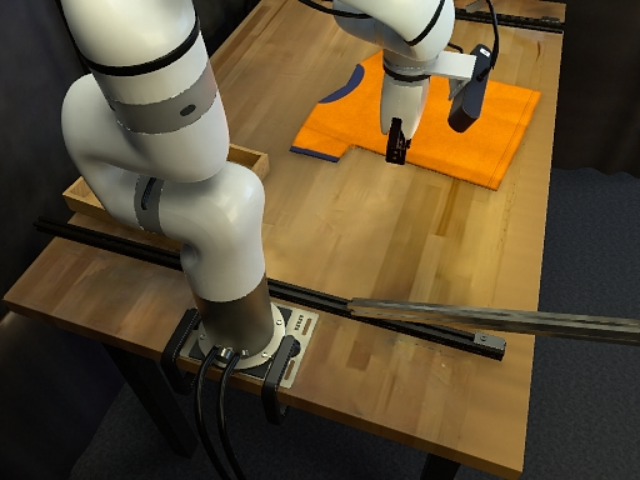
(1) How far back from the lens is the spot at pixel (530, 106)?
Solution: Approximately 111.1 cm
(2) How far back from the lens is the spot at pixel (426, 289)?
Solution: Approximately 83.3 cm
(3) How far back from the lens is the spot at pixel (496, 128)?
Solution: Approximately 107.0 cm
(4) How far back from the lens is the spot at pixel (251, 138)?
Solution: Approximately 108.2 cm
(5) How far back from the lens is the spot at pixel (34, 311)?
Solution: Approximately 83.8 cm
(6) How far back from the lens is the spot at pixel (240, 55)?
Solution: Approximately 128.2 cm
